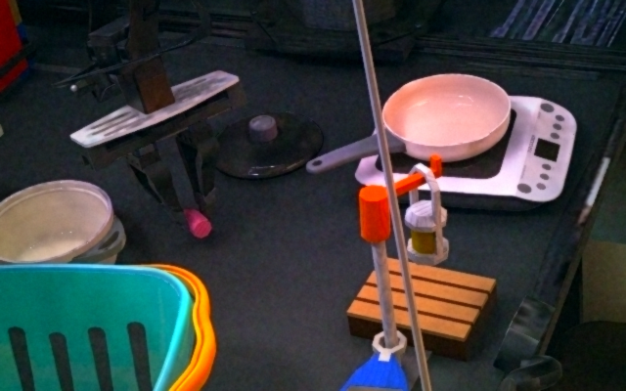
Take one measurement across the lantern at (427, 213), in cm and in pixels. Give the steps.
True size ≈ 3.1 cm
Edges: (405, 215), (446, 213)
Size in pixels = √((446 - 405)² + (215 - 213)²) = 41 px
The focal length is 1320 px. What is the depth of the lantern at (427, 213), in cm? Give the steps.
Distance from the camera = focal length × true size / size in pixels = 1320 × 3.1 / 41 = 99.8 cm
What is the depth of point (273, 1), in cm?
147.3
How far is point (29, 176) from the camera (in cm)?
131.8
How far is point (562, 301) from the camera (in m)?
1.098
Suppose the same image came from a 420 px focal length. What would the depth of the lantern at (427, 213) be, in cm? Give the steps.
Distance from the camera = focal length × true size / size in pixels = 420 × 3.1 / 41 = 31.8 cm
